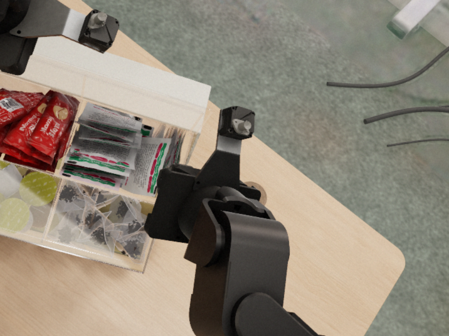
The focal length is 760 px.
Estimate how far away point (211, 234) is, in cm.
62.6
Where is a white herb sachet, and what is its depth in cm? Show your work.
Location: (127, 124)
Edge pixels: (83, 110), (141, 127)
Apparent size = √((141 - 83)² + (127 - 110)²) = 60 px
Physical size ≈ 6.9 cm
Depth = focal length · physical size / apparent size = 760 · 6.9 / 60 = 87.4 cm
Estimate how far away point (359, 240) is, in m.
1.153
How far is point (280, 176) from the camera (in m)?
1.158
